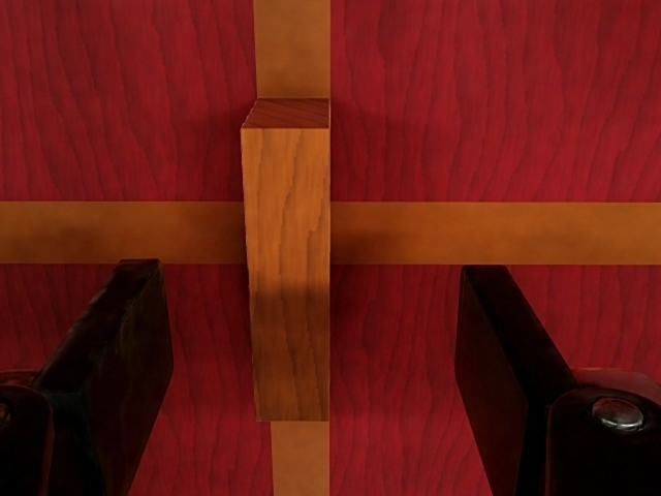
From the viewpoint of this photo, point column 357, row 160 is 0.130 meters away.
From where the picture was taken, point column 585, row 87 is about 0.124 meters away.
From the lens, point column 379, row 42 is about 0.121 meters away.
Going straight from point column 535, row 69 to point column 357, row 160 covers 0.038 meters.
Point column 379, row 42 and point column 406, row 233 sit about 0.039 meters from each other.
